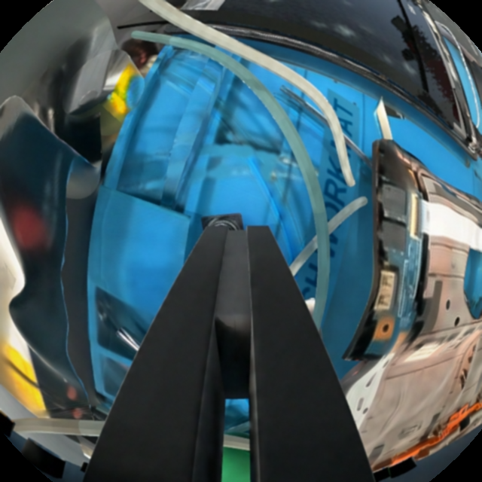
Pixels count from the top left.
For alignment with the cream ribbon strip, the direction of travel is right.
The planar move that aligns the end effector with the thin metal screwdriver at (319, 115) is 39 millimeters to the right and 57 millimeters up.
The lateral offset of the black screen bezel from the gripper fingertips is 120 millimeters to the right.
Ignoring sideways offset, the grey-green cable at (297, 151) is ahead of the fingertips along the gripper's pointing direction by 17 millimeters.
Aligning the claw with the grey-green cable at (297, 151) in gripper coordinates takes 21 millimeters to the right and 37 millimeters up.
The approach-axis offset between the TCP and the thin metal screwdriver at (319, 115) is 46 millimeters.
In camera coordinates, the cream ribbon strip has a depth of 86 millimeters.
